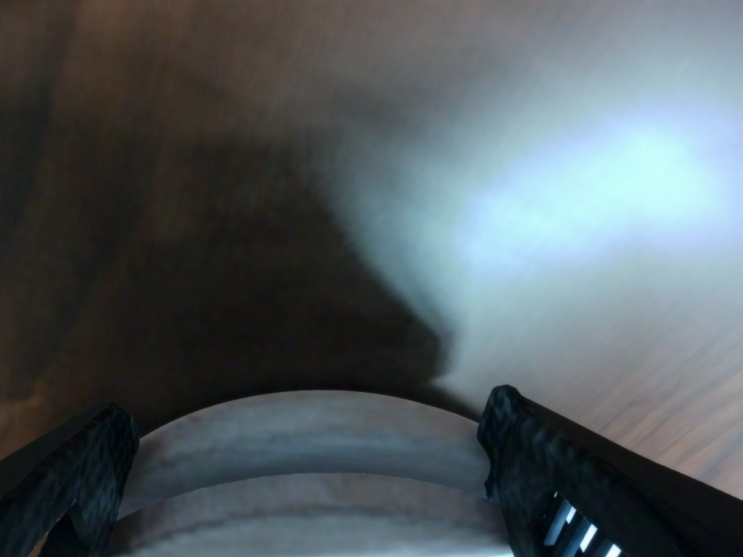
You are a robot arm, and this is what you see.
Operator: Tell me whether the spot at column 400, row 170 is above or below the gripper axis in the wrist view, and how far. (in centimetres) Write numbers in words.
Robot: Five centimetres up.
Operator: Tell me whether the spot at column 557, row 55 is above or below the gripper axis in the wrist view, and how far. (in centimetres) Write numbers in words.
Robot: Seven centimetres up.
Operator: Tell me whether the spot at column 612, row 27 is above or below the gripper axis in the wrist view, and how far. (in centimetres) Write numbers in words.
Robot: Eight centimetres up.
